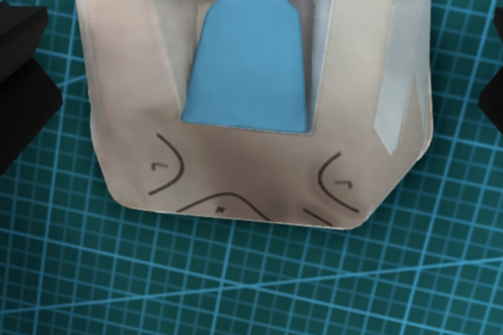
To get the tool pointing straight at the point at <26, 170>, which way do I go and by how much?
Left by 65mm, down by 39mm.
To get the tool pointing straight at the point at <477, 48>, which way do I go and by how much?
Right by 50mm, down by 5mm.
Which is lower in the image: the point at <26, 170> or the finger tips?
The point at <26, 170>.
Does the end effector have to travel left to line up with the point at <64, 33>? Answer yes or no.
Yes.
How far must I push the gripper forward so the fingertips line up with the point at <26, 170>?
9mm.
